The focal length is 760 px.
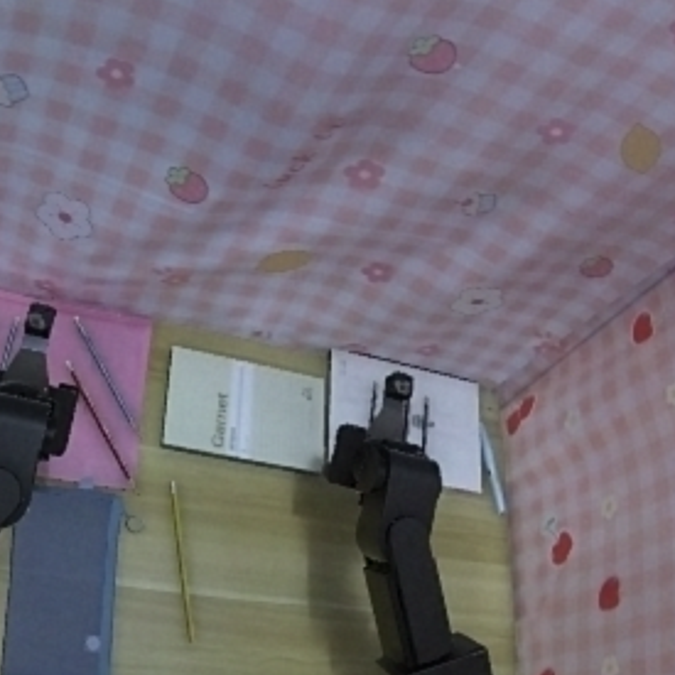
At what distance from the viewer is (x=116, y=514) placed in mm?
810

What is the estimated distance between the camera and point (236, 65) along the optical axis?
24.53 inches

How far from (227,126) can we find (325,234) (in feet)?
0.68

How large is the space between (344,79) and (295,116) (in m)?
0.06

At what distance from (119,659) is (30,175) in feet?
1.72

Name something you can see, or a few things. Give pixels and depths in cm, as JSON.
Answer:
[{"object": "cream notebook", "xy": [239, 411], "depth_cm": 93.5}, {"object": "blue pen pouch", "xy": [67, 553], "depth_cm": 75.9}]

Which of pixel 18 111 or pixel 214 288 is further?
pixel 214 288

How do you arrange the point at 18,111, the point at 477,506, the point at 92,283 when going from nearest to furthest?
the point at 18,111, the point at 92,283, the point at 477,506

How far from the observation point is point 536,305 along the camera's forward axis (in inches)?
37.81

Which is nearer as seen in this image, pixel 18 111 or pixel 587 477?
pixel 18 111

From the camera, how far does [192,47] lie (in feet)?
2.02

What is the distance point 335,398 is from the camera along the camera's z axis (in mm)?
1010

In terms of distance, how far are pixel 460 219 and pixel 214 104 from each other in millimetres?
309

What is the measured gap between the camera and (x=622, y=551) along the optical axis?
832 millimetres

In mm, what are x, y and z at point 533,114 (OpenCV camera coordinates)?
(187, -216, 691)

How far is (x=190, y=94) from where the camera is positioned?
0.66 metres

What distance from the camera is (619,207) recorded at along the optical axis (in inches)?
30.90

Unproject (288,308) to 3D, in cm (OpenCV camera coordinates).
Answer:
(-6.3, -3.8, 98.2)
